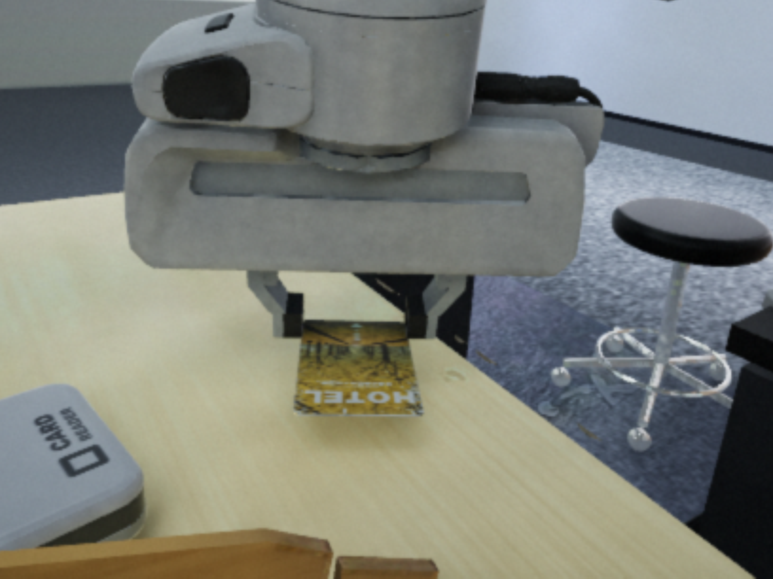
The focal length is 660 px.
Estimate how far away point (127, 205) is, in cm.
27.1
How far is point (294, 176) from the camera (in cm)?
27.6
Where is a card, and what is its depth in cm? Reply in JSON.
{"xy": [345, 368], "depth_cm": 30.4}
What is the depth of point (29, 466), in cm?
23.3
